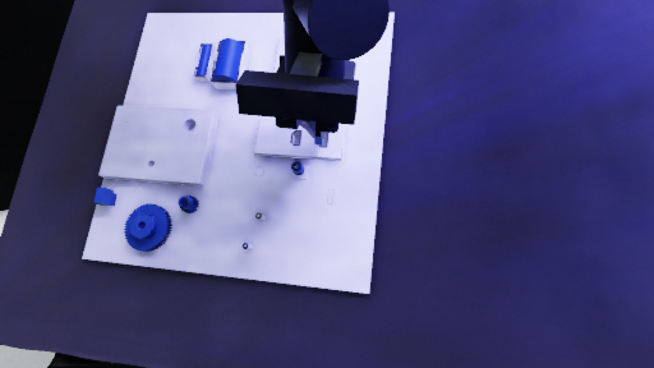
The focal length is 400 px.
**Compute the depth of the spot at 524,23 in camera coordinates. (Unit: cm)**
53.7 centimetres

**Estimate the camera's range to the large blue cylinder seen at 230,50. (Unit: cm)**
55.3 centimetres

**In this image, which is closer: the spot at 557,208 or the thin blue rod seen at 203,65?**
the spot at 557,208

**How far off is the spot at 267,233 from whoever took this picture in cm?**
50.8 centimetres

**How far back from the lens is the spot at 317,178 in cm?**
51.7 centimetres

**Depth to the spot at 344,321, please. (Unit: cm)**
47.1 centimetres

